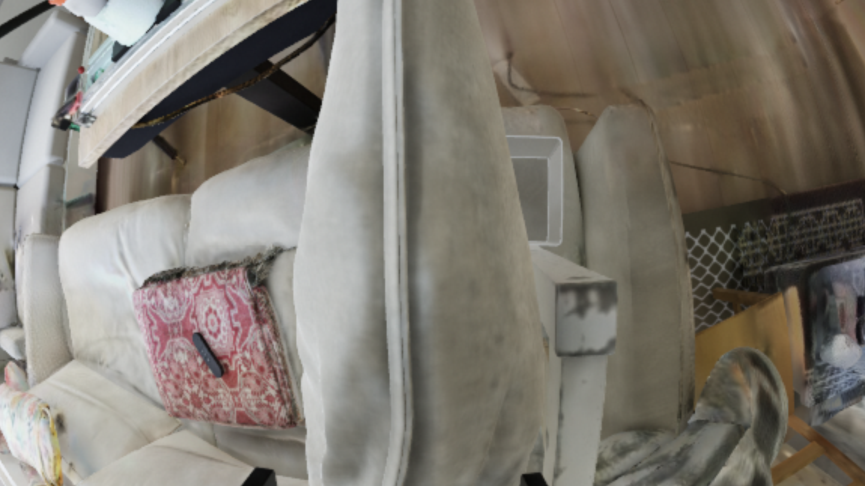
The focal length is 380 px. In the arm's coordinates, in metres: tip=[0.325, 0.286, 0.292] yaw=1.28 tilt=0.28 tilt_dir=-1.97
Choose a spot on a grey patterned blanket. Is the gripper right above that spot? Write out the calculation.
Grey patterned blanket: at (742, 379)
Going straight down, the gripper lands at: (470, 357)
Gap right in the image ≈ 0.320 m
Gap up in the image ≈ -0.064 m
Image right, in the arm's axes = (cos(yaw), sin(yaw)) = (cos(1.28), sin(1.28)) = (0.287, 0.958)
Image up, in the arm's axes = (-sin(yaw), cos(yaw)) = (-0.958, 0.287)
Move = gap right · image right + gap up · image up = 0.320 · (0.287, 0.958) + (-0.064) · (-0.958, 0.287) = (0.153, 0.288) m
Goal = tip + move = (0.325, 0.286) + (0.153, 0.288) = (0.478, 0.574) m
Length of the move = √(0.153² + 0.288²) = 0.326 m
Lined up (within 0.02 m)? 0.326 ≥ 0.02, so no
